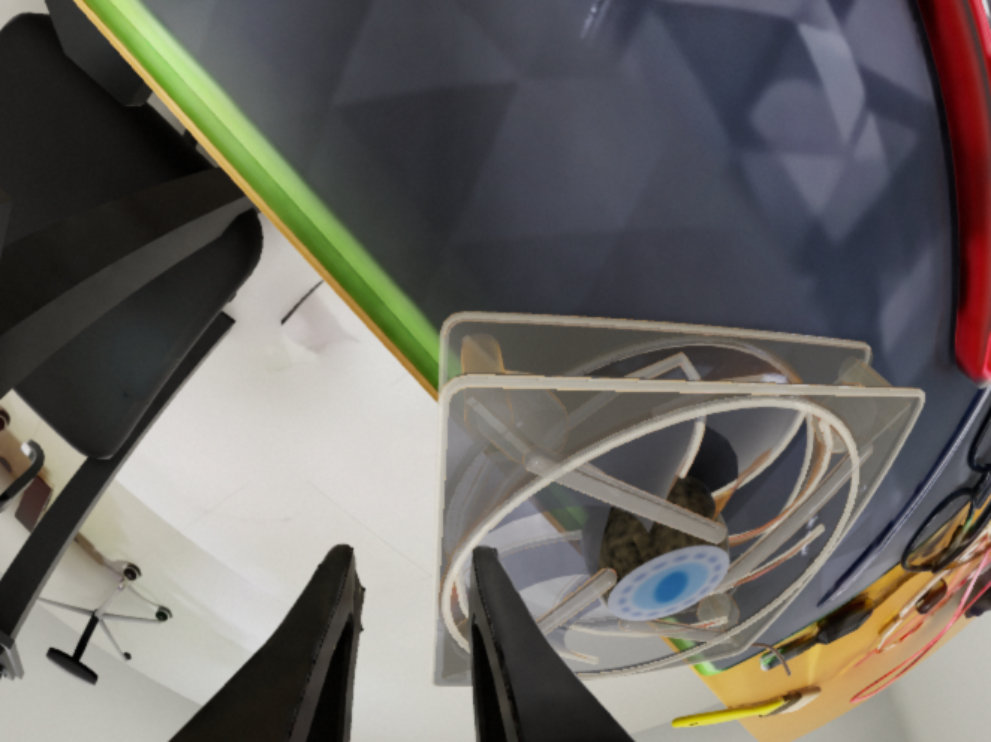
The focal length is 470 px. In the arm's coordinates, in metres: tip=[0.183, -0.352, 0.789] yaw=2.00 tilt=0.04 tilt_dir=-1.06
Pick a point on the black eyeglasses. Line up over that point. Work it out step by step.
Black eyeglasses: at (939, 509)
Where the gripper would land: (442, 168)
Offset right in the image ≈ 0.262 m
Offset up in the image ≈ -0.036 m
Image right, in the arm's axes = (cos(yaw), sin(yaw)) = (cos(2.00), sin(2.00)) = (-0.416, 0.909)
Image up, in the arm's axes = (-sin(yaw), cos(yaw)) = (-0.909, -0.416)
Move = offset right × image right + offset up × image up = 0.262 × (-0.416, 0.909) + (-0.036) × (-0.909, -0.416) = (-0.076, 0.253) m
Goal = tip + move = (0.183, -0.352) + (-0.076, 0.253) = (0.107, -0.099) m
Length of the move = √((-0.076)² + 0.253²) = 0.264 m
Already lined up (within 0.02 m)? 0.264 ≥ 0.02, so no
